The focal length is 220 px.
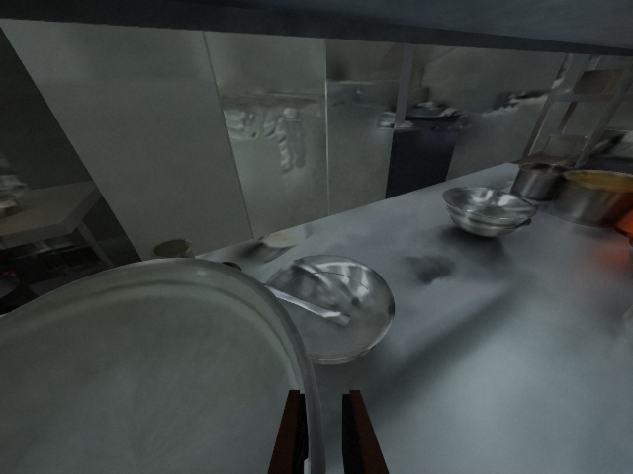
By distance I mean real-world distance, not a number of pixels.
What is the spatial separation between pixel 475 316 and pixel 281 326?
19.33 inches

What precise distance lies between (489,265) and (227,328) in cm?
66.8

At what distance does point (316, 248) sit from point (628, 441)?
0.613 meters

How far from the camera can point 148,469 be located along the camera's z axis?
115 mm

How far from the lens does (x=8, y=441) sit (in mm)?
120

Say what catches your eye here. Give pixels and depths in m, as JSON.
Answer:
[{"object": "metal utensil", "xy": [341, 321], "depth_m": 0.410}]

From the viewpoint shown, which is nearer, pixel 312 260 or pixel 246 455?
pixel 246 455

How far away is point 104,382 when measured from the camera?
0.145 m

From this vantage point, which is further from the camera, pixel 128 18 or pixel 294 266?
pixel 294 266

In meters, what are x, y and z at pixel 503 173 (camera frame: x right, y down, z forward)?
(1.019, -0.347, 1.192)

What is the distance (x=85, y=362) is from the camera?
147mm

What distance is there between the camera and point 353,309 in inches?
17.45

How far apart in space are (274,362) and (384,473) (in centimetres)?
9.3

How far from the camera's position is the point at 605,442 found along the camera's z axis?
28.4 centimetres

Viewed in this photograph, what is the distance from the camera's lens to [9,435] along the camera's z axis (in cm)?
12.1

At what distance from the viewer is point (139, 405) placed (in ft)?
0.443

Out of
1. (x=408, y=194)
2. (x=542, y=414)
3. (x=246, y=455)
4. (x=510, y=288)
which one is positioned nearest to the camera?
(x=246, y=455)

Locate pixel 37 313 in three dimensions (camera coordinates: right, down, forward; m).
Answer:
(-0.162, 0.045, 0.127)
